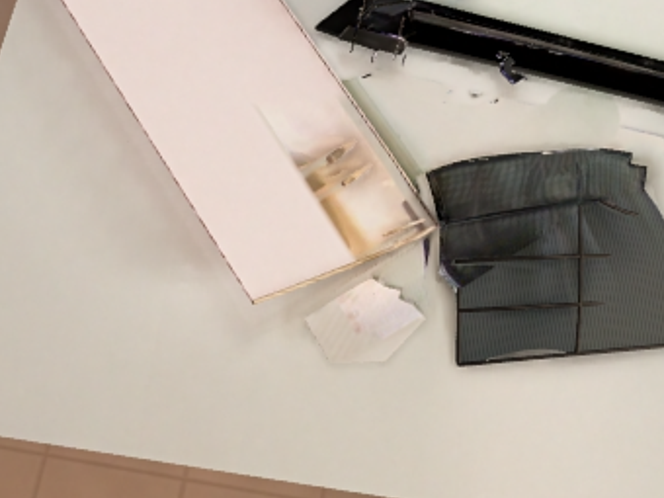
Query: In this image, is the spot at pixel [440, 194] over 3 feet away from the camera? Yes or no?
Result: yes
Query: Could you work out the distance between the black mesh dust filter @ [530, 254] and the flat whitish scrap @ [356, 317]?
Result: 0.8 feet
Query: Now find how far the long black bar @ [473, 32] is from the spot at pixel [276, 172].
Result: 1.1 feet
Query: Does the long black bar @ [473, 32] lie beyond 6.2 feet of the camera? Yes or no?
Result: no
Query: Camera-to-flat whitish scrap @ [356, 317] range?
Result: 4.6 feet
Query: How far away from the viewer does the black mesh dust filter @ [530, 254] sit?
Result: 4.7 feet
